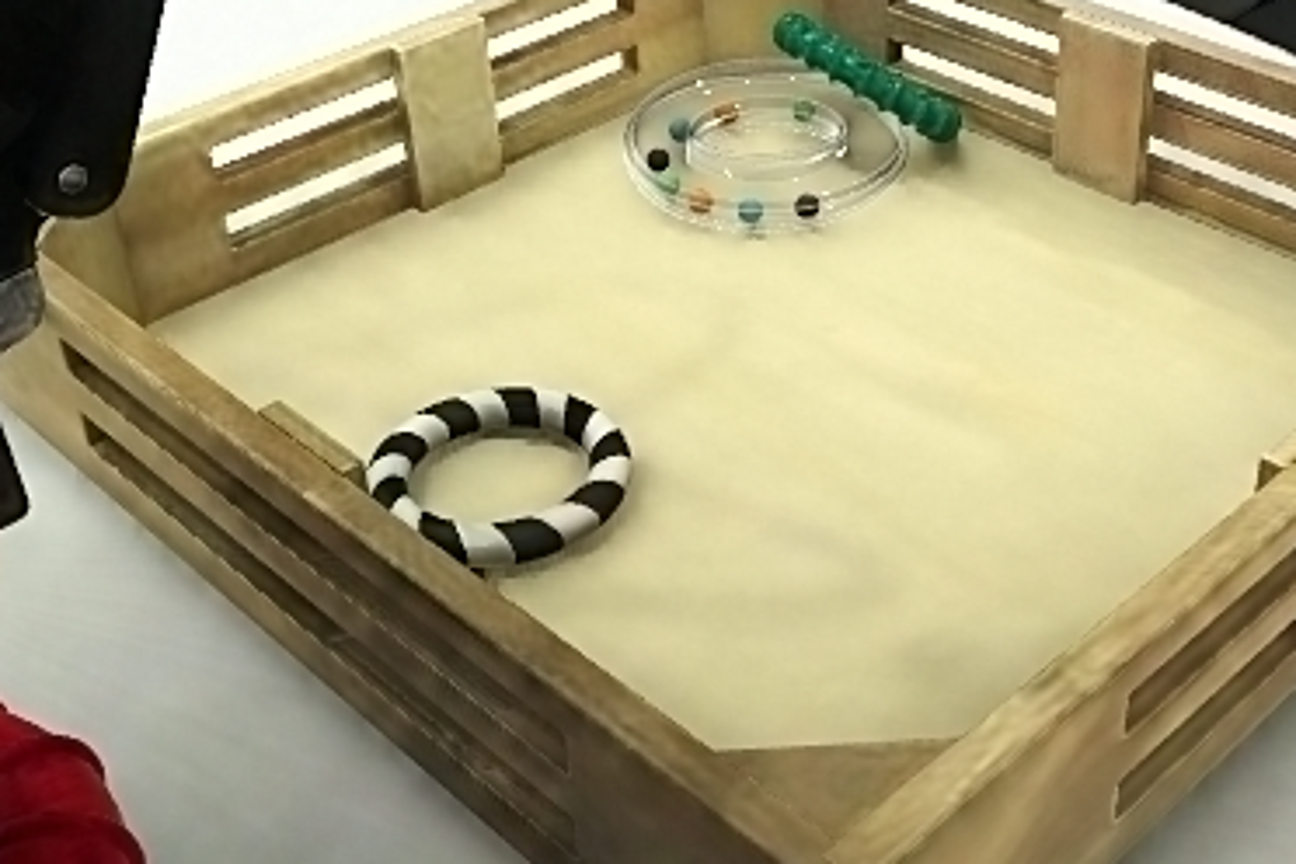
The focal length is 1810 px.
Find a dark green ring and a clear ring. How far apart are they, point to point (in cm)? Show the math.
Dark green ring: pixel (914, 102), depth ≈ 52.2 cm
Clear ring: pixel (771, 200), depth ≈ 50.1 cm
Gap across the image ≈ 5.0 cm
Depth gap = 52.2 - 50.1 = 2.1 cm
Straight-line distance = √(gap across the image² + depth gap²) = √(5.0² + 2.1²) = 5.4 cm
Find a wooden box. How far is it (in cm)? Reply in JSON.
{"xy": [1050, 517], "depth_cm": 40.7}
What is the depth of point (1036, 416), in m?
0.439
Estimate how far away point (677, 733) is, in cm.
28.4
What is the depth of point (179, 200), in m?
0.474
